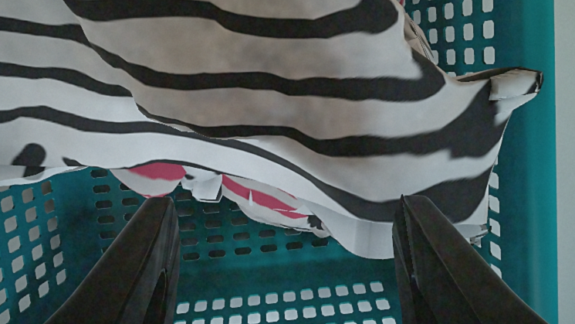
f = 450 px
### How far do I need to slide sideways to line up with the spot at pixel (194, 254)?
Left: 0.056 m

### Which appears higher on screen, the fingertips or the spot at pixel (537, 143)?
The spot at pixel (537, 143)

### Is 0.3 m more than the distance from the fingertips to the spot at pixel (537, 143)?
Yep

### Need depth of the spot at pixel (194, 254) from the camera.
~0.281 m

